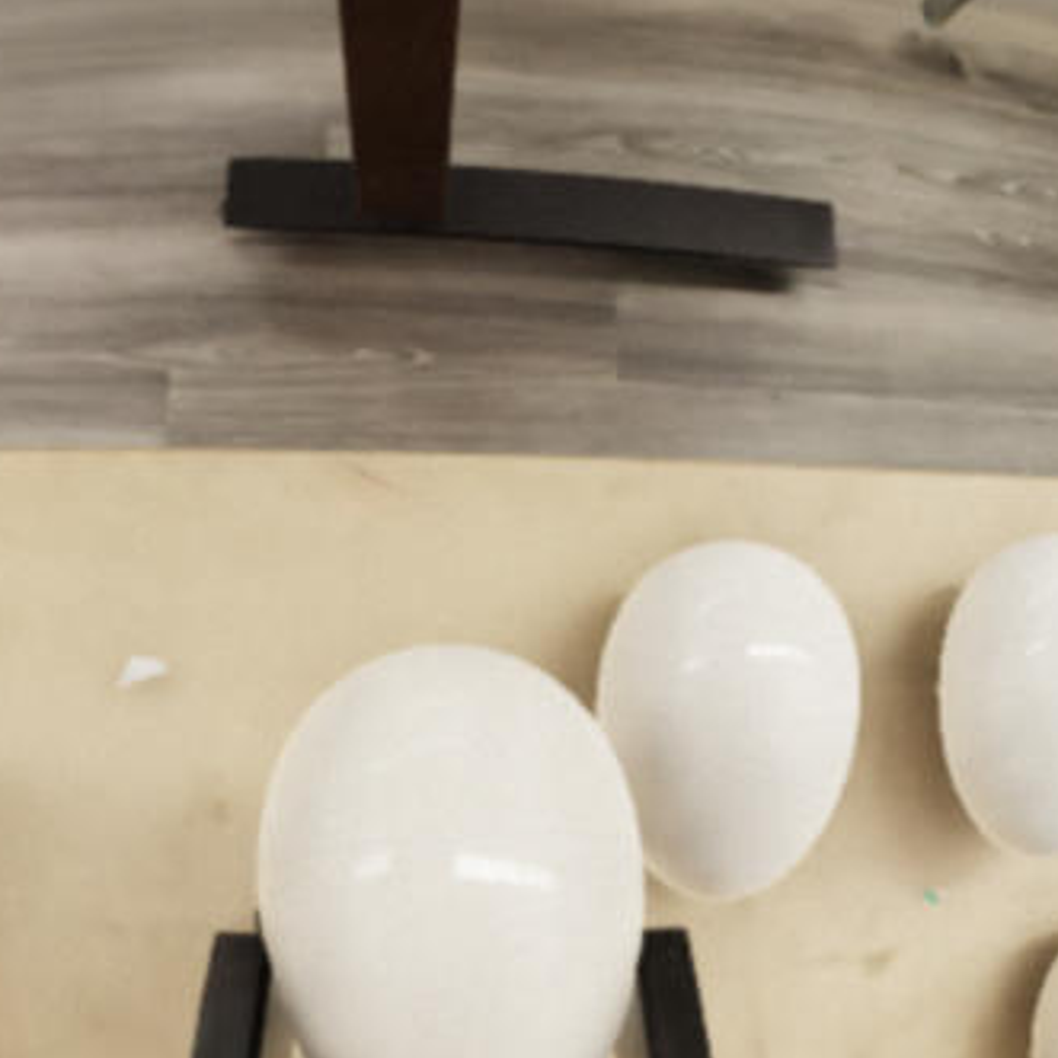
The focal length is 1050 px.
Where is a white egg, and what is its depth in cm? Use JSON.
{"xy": [455, 771], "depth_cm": 10.4}
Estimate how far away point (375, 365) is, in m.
1.142
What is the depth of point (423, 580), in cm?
19.6
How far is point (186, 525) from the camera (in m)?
0.194
